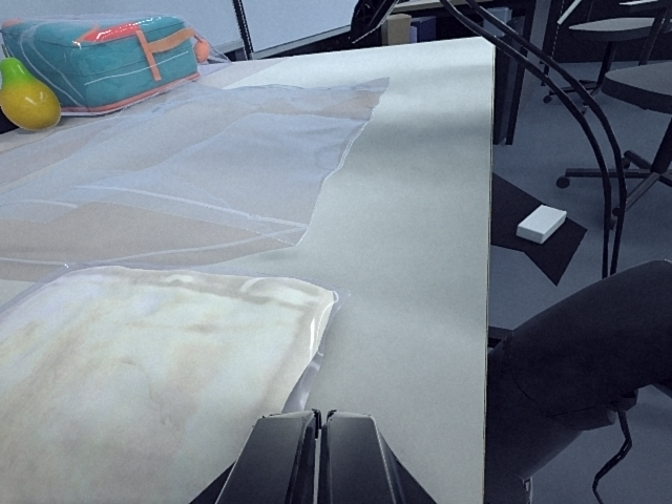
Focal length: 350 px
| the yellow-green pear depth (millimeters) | 473 |
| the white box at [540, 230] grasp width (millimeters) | 113 |
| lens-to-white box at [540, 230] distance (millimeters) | 1320 |
